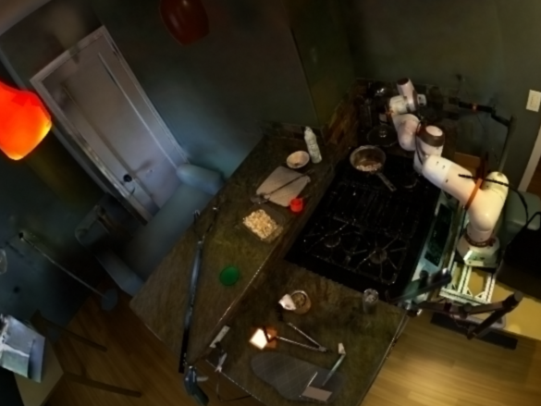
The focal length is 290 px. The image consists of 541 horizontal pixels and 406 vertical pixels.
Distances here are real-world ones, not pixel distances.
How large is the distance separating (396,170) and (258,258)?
33.56 inches

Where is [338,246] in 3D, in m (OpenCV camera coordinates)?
(0.307, 0.197, 1.257)

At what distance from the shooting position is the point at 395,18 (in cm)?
113.4

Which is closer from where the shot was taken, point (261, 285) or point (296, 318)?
point (296, 318)

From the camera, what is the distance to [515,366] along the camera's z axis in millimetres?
1193

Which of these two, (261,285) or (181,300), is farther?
(261,285)

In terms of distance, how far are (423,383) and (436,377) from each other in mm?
98

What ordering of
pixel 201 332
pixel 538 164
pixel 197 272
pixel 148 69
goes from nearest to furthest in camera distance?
1. pixel 201 332
2. pixel 197 272
3. pixel 148 69
4. pixel 538 164

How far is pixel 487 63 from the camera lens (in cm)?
100.8

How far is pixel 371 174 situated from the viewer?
1.30m

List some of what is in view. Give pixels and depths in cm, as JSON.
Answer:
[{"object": "stovetop grate", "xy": [397, 272], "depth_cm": 105.2}, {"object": "saucepan", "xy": [370, 155], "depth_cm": 141.9}]

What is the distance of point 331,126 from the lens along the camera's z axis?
4.690 feet

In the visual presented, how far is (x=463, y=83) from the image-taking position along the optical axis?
118.1cm

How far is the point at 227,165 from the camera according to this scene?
2.27 metres

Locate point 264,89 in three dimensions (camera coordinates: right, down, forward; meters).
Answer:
(-0.025, -0.569, 1.359)

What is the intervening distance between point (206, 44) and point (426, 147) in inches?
45.71

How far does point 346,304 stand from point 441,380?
1.13 metres

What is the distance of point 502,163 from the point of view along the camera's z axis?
1135mm
